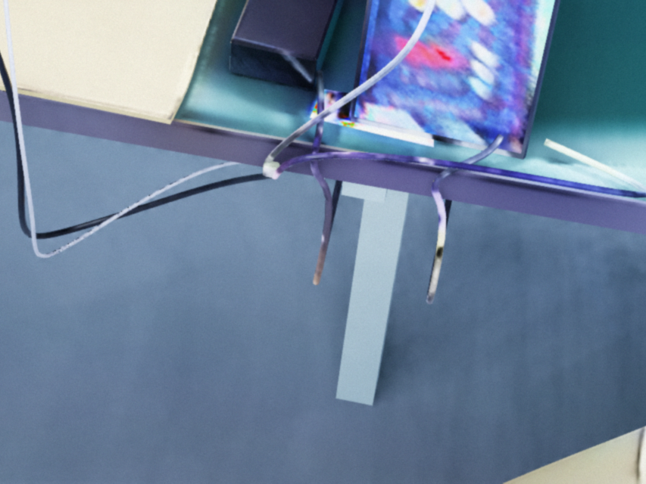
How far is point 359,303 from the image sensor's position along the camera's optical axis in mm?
1711

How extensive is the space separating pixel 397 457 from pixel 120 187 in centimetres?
48.4

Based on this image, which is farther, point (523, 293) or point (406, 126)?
point (523, 293)

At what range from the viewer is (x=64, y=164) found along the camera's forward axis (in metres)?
2.029

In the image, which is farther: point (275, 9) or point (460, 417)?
point (460, 417)

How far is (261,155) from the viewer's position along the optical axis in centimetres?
110.7

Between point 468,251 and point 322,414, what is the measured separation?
0.973ft

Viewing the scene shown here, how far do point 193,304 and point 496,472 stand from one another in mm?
385

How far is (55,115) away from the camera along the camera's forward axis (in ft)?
3.645

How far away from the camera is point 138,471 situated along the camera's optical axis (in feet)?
5.746

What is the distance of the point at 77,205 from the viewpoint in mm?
1988

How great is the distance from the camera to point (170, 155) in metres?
2.053

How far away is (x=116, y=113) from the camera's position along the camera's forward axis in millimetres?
1095

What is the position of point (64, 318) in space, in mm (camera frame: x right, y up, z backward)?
(-282, -83, -1876)

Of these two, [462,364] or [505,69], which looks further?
[462,364]

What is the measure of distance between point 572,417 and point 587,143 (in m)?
0.774

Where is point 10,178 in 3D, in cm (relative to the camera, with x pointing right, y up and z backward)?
(-36.5, 7.4, -200.7)

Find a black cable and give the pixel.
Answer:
(21,216)
